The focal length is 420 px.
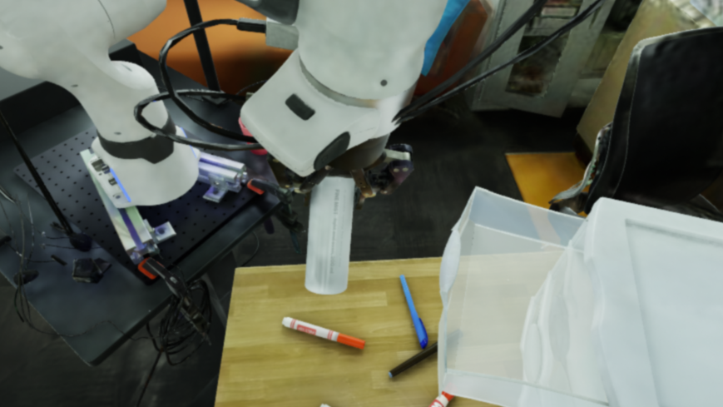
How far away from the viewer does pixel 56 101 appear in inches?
40.57

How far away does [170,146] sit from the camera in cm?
75.2

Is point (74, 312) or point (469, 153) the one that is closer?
point (74, 312)

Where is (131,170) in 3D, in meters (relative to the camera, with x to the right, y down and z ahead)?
(-0.397, -0.058, 0.740)

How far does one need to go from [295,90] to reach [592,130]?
197.5cm

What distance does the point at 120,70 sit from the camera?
2.090 feet

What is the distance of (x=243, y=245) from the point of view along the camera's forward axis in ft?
5.673

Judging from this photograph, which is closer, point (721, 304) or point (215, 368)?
point (721, 304)

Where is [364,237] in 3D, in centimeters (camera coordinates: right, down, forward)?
(1.5, 14.1, 176.9)

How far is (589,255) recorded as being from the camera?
1.494 feet

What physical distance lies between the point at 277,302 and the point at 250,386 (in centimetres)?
14.0

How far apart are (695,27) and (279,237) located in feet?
5.444

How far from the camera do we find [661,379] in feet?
1.221

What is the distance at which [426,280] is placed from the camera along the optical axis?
0.776 m

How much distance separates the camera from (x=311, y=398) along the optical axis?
64.3 cm

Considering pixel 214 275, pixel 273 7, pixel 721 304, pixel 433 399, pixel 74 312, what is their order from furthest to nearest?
pixel 214 275
pixel 74 312
pixel 433 399
pixel 721 304
pixel 273 7

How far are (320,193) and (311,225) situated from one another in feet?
0.128
